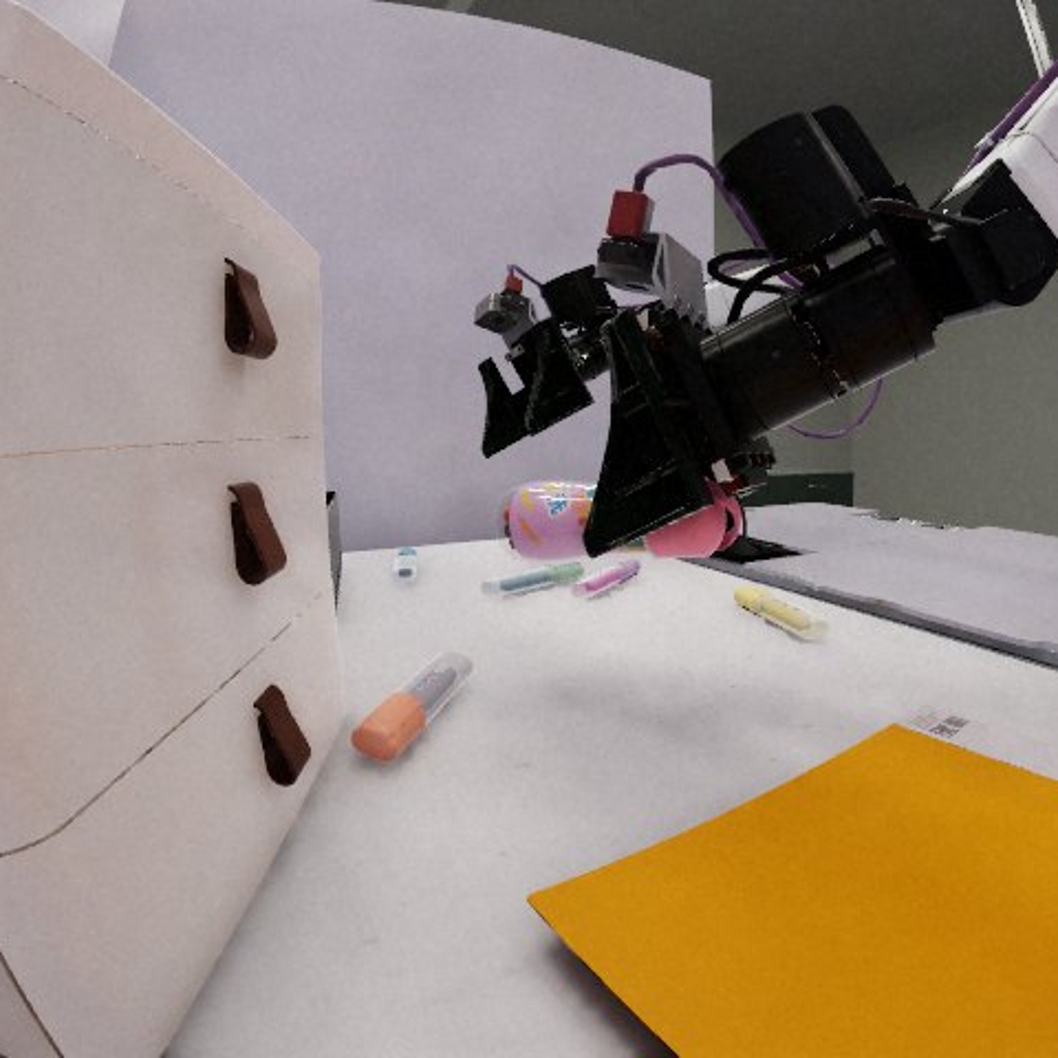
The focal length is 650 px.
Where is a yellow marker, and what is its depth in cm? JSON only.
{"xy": [810, 620], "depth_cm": 43.9}
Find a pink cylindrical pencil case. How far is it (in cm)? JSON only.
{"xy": [525, 519], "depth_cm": 36.2}
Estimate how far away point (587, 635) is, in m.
0.484
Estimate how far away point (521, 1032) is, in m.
0.137
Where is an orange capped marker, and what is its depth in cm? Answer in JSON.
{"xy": [448, 666], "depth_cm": 37.9}
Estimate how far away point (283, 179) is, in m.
0.831
